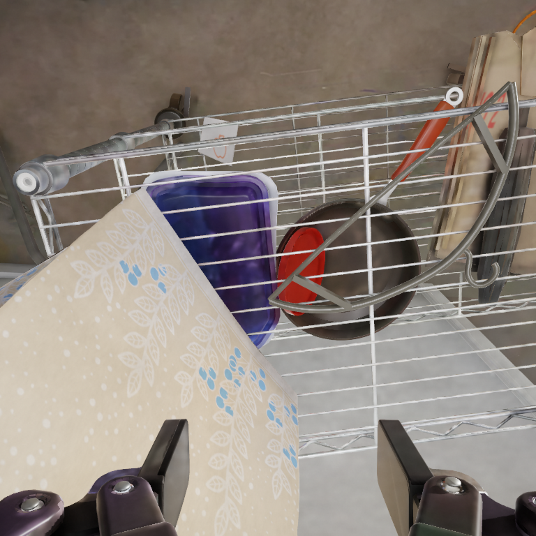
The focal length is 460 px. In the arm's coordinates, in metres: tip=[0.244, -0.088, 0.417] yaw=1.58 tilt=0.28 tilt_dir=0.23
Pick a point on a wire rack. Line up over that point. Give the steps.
Wire rack: pixel (30, 178)
Spot straight below the gripper: (248, 177)
Gap right in the image ≈ -0.205 m
Gap up in the image ≈ 0.035 m
Image right, in the arm's axes = (cos(yaw), sin(yaw)) = (cos(1.58), sin(1.58)) = (-0.009, 1.000)
Image up, in the arm's axes = (-sin(yaw), cos(yaw)) = (-1.000, -0.009)
Move = gap right × image right + gap up × image up = -0.205 × (-0.009, 1.000) + 0.035 × (-1.000, -0.009) = (-0.033, -0.205) m
Target = tip + move = (0.244, -0.088) + (-0.033, -0.205) = (0.211, -0.293) m
Distance to move = √((-0.033)² + (-0.205)²) = 0.208 m
Already lined up (within 0.02 m)? 0.208 ≥ 0.02, so no
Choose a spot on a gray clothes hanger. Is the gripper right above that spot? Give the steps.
Gray clothes hanger: pixel (499, 183)
Spot straight below the gripper: (248, 177)
Gap right in the image ≈ 0.243 m
Gap up in the image ≈ 0.027 m
Image right, in the arm's axes = (cos(yaw), sin(yaw)) = (cos(1.58), sin(1.58)) = (-0.009, 1.000)
Image up, in the arm's axes = (-sin(yaw), cos(yaw)) = (-1.000, -0.009)
Move = gap right × image right + gap up × image up = 0.243 × (-0.009, 1.000) + 0.027 × (-1.000, -0.009) = (-0.029, 0.243) m
Target = tip + move = (0.244, -0.088) + (-0.029, 0.243) = (0.215, 0.155) m
Distance to move = √((-0.029)² + 0.243²) = 0.245 m
Lined up (within 0.02 m)? 0.245 ≥ 0.02, so no
